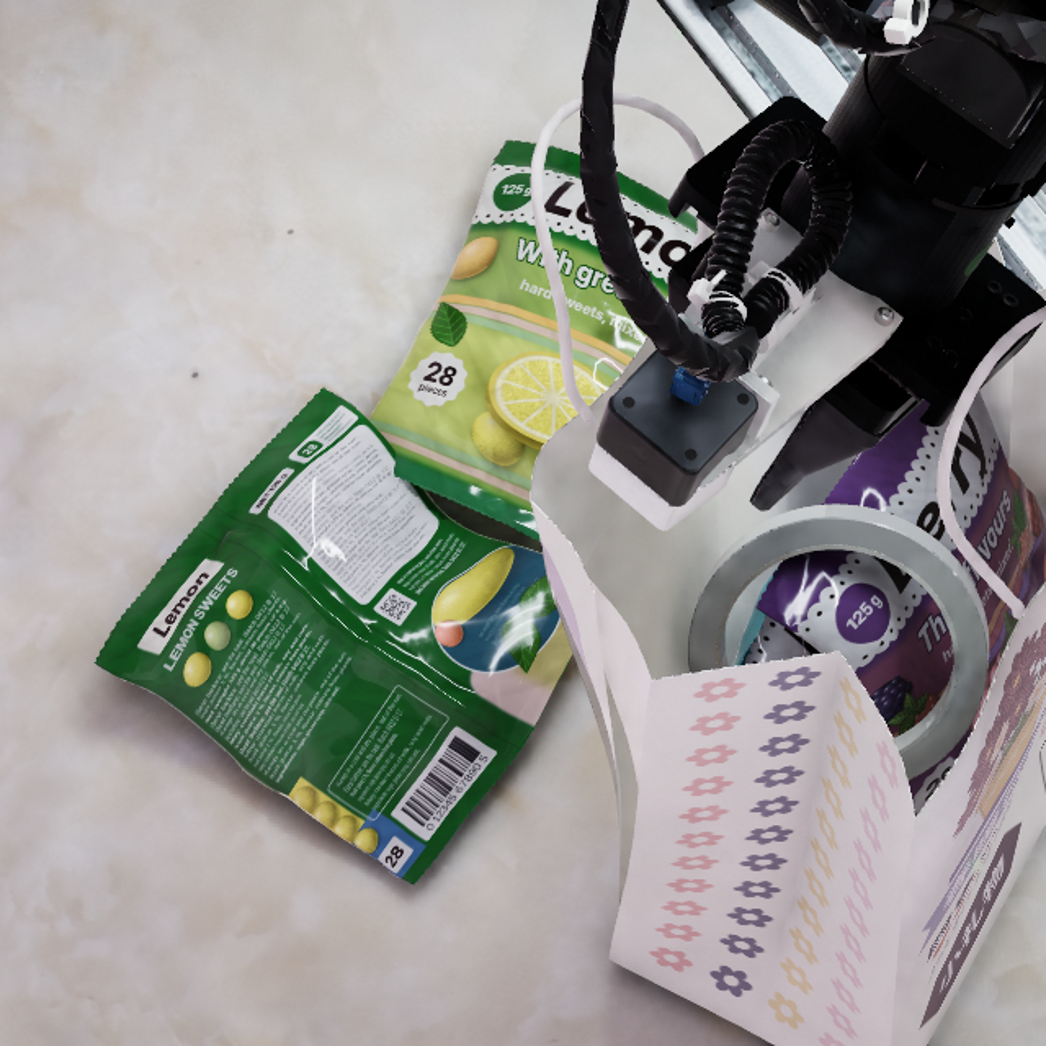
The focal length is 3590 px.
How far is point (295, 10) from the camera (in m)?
1.481
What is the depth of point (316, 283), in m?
1.427
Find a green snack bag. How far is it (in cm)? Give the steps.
Location: (419, 651)
Endpoints: (202, 517), (512, 761)
Apparent span = sqrt((512 - 202)^2 + (761 - 517)^2) = 395 px
True span ≈ 15.0 cm
Distance from the camera = focal length * true span / apparent span = 3590 * 15.0 / 395 = 136.3 cm
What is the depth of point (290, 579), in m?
1.330
